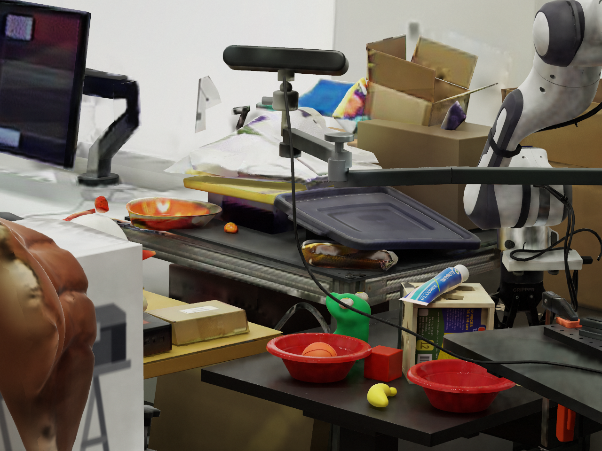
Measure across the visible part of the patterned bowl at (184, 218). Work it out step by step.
True size ≈ 17.5 cm
Opposite edges: (128, 213), (217, 213)
Size in the image = 217 − 128 = 89 px
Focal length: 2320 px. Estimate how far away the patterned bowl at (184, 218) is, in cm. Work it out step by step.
Depth = focal length × true size / size in the image = 2320 × 17.5 / 89 = 456.2 cm
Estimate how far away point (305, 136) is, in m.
3.168
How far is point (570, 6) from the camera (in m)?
3.544
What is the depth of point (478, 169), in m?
3.037
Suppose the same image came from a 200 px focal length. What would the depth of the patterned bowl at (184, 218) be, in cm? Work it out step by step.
Depth = focal length × true size / size in the image = 200 × 17.5 / 89 = 39.3 cm
